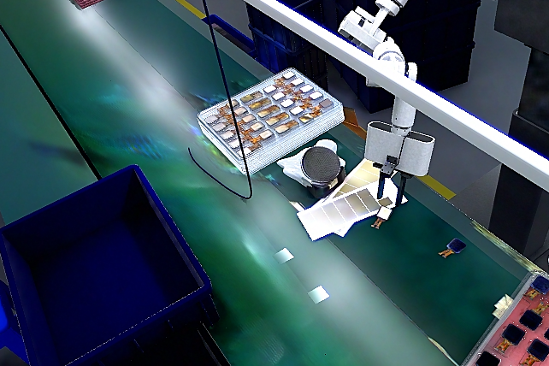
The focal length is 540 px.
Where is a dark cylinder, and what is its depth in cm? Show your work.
Position in the image: (329, 173)
Edge pixels: (304, 149), (327, 195)
Span in pixels = √((327 − 304)² + (195 − 149)²) = 51 px
Actual span ≈ 15.1 cm
Depth = focal length × actual span / span in pixels = 540 × 15.1 / 51 = 159.9 cm
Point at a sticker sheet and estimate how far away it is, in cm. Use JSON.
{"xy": [330, 221], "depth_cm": 143.1}
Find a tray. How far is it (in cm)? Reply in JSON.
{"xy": [280, 102], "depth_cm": 173.3}
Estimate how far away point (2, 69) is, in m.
2.250
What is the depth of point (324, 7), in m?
3.007
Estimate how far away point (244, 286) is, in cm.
133.6
